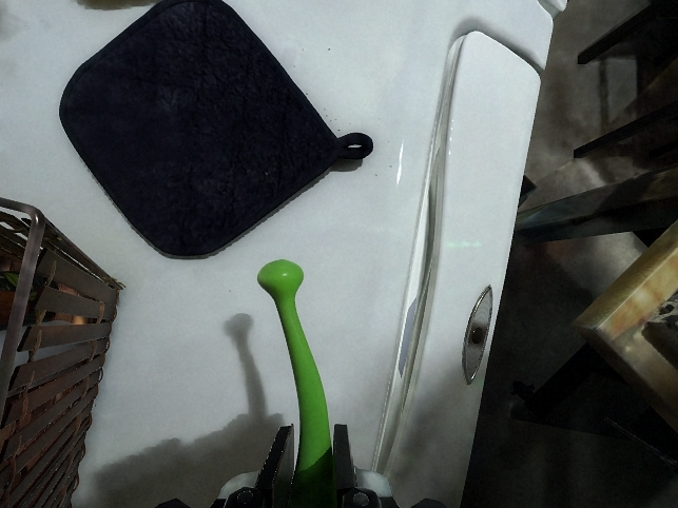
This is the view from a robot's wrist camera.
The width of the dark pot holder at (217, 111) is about 6.3in.
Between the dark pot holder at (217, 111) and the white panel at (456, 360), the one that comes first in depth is the dark pot holder.
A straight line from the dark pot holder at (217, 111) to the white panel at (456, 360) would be 11.4in long.
